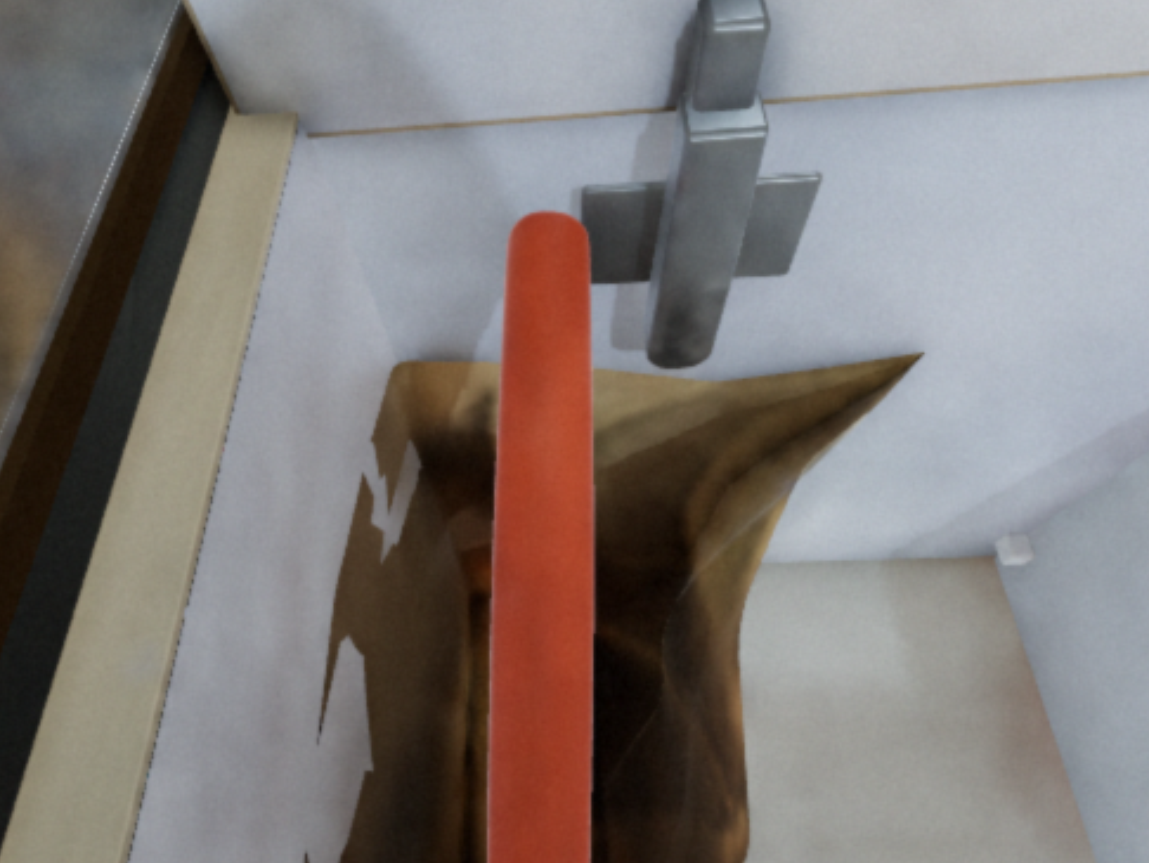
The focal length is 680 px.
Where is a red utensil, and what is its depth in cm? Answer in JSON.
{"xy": [537, 251], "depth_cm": 12.8}
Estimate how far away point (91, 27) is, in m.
0.13
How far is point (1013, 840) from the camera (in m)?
0.32
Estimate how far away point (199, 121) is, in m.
0.14
